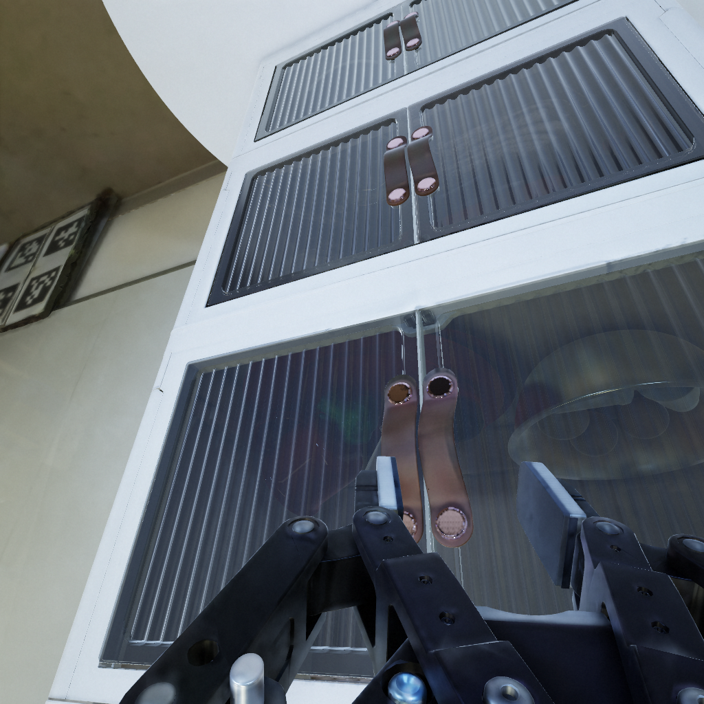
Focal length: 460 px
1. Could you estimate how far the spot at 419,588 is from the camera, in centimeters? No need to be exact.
8 cm
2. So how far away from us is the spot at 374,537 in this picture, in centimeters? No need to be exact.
11 cm
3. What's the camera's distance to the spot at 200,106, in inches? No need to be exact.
31 in
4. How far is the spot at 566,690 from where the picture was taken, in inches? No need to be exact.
3 in
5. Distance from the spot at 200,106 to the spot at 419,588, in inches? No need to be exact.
35 in
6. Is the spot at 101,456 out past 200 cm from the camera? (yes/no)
no
